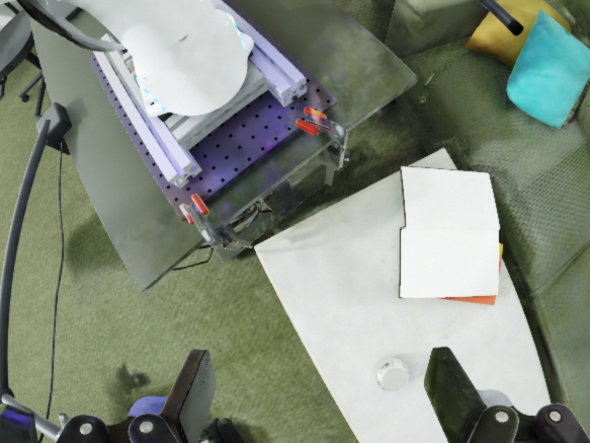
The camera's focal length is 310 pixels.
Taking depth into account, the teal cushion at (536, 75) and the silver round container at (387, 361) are 84.3 cm apart.
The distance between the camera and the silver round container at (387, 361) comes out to 65.5 cm.
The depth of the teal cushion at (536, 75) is 60.0 cm.
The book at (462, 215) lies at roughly 63.4 cm from the camera.
